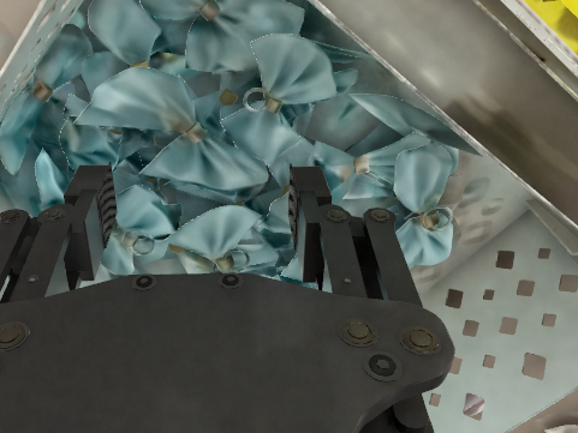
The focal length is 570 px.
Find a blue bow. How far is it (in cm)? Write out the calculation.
Location: (132, 103)
Edge pixels: (102, 82), (246, 188)
Size in pixels = sqrt((246 - 102)**2 + (188 - 82)**2) = 179 px
Actual size ~ 5.6 cm
Distance = focal length * actual size / size in pixels = 570 * 5.6 / 179 = 17.8 cm
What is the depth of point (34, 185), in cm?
20.6
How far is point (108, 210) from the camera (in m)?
0.157
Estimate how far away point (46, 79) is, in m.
0.179
